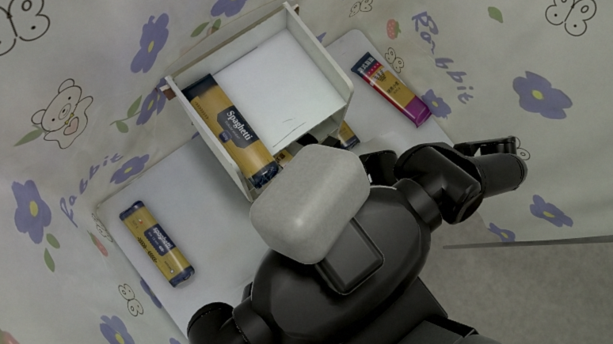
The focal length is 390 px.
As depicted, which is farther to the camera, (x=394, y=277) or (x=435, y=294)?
(x=435, y=294)

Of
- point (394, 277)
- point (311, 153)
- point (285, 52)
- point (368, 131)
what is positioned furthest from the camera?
point (368, 131)

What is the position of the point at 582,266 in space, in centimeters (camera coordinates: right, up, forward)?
(144.5, -49.3, 200.8)

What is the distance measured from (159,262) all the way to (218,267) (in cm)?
16.7

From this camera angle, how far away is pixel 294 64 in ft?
3.172

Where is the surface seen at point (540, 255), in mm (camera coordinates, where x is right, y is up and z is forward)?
(1218, -437, 2003)

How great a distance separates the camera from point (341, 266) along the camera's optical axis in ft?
1.635

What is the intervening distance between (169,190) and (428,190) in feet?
2.748

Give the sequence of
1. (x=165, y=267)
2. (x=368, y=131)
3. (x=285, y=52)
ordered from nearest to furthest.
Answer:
1. (x=285, y=52)
2. (x=165, y=267)
3. (x=368, y=131)

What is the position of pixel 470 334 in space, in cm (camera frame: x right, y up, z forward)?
(20.6, -20.5, 48.3)

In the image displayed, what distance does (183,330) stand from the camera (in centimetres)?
112.3

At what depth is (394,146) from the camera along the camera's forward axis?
1.287m

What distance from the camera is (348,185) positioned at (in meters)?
0.493

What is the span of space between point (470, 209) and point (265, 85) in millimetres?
549

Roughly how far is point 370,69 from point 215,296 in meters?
0.869

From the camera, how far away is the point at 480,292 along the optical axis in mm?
1940

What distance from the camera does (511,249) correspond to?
6.559 ft

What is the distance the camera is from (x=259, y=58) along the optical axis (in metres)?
0.963

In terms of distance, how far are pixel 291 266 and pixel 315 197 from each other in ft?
0.507

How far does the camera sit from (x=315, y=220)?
0.462 meters

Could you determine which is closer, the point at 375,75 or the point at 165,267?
the point at 165,267

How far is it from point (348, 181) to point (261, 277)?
21.0cm

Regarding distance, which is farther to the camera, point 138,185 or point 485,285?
point 485,285
